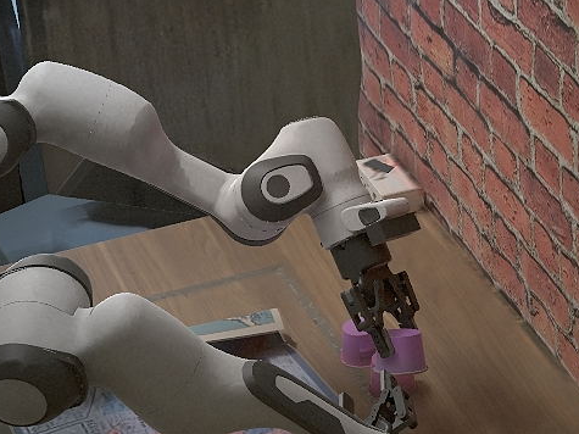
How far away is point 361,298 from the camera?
314.1 cm

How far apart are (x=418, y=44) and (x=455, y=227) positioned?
0.299 m

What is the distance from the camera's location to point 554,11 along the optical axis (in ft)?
10.269

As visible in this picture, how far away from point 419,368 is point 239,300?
21.21 inches

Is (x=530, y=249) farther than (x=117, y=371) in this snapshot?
Yes

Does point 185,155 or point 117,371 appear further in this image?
point 185,155

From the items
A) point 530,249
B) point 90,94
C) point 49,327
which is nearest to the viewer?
point 49,327

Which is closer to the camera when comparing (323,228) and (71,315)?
(71,315)

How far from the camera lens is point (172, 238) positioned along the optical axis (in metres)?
3.828

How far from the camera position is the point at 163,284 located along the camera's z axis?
369.9 centimetres

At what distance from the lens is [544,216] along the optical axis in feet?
10.844

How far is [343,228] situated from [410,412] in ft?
1.326

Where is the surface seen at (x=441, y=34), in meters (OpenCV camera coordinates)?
(0.234, -0.280, 3.578)

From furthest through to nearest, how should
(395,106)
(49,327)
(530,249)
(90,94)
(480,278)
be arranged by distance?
(395,106) > (480,278) > (530,249) > (90,94) > (49,327)

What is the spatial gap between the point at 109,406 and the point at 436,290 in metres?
0.555

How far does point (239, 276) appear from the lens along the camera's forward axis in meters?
3.700

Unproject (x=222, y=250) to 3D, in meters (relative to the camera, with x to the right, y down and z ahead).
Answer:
(-0.109, 0.054, 3.777)

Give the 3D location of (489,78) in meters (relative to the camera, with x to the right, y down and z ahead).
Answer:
(0.293, -0.203, 3.412)

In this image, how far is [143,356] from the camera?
2508mm

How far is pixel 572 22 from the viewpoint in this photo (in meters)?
3.075

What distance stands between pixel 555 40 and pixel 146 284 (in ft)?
2.889

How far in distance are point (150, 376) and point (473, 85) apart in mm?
1120

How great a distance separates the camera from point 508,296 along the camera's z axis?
3.545 metres
